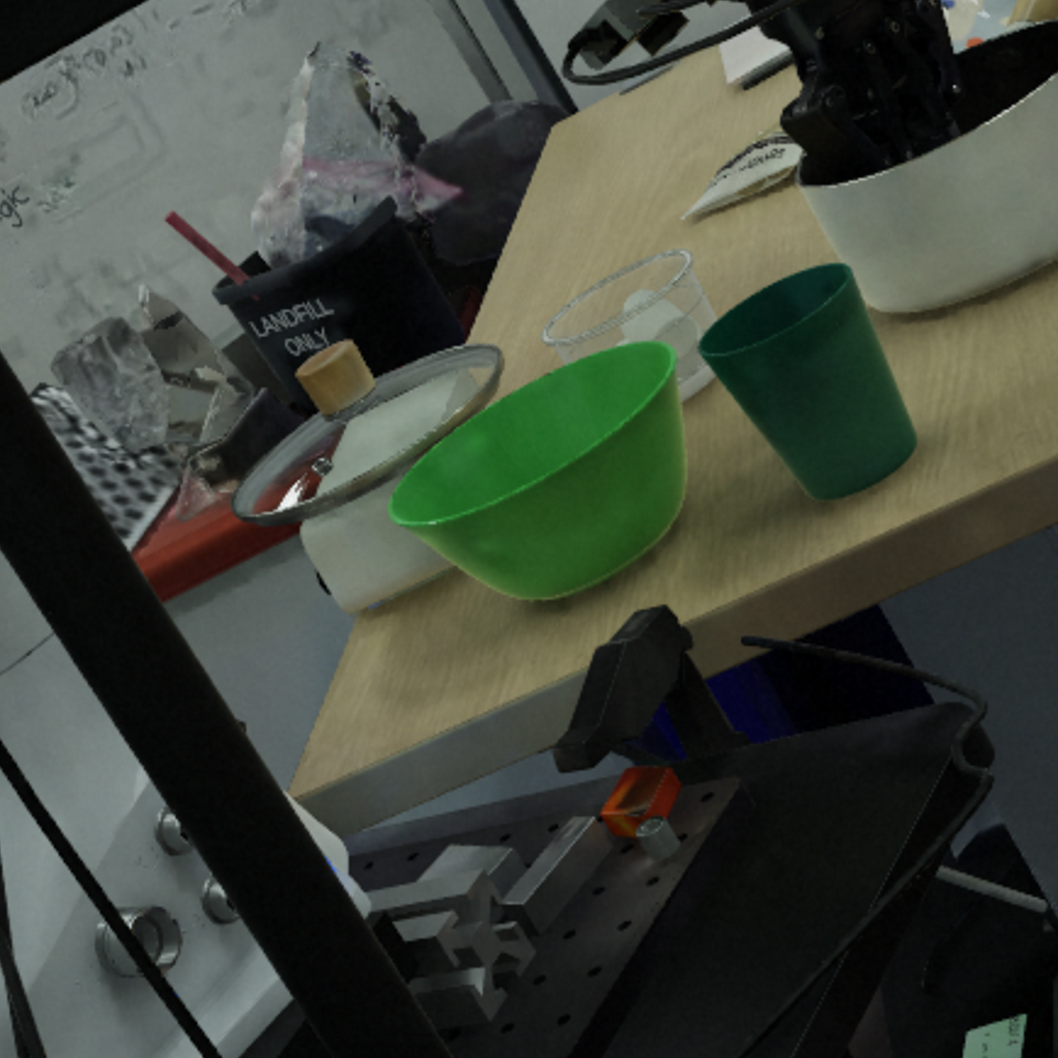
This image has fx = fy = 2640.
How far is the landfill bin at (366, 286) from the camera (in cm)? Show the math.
Physical size ≈ 21.6 cm
Edge pixels: (233, 314), (414, 175)
Size in pixels = √((414 − 233)² + (314 − 175)²) = 228 px
Depth = focal length × physical size ÷ size in pixels = 2640 × 21.6 ÷ 228 = 250.1 cm
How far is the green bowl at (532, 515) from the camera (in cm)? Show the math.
Physical size ≈ 12.9 cm
Edge pixels: (433, 548), (682, 423)
Size in pixels = √((682 − 433)² + (548 − 423)²) = 279 px
Depth = focal length × physical size ÷ size in pixels = 2640 × 12.9 ÷ 279 = 122.1 cm
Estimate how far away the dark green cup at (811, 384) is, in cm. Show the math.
Physical size ≈ 10.6 cm
Edge pixels: (763, 287), (864, 489)
Size in pixels = √((864 − 763)² + (489 − 287)²) = 226 px
Depth = focal length × physical size ÷ size in pixels = 2640 × 10.6 ÷ 226 = 123.8 cm
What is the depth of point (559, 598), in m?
1.241
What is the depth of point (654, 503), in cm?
121.4
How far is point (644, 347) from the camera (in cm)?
128.0
